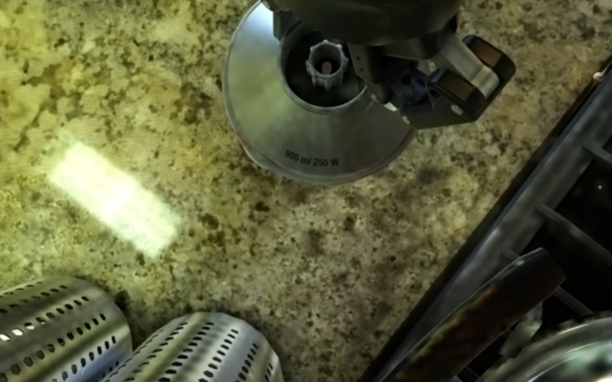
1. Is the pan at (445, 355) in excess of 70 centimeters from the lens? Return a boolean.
False
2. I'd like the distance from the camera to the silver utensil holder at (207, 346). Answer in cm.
About 33.3 centimeters from the camera.
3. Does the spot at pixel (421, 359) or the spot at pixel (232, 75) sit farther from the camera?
The spot at pixel (232, 75) is further away.
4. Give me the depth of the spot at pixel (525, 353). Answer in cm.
Maybe 31.5 centimeters.
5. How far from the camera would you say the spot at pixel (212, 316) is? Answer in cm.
It's about 39.7 centimeters away.
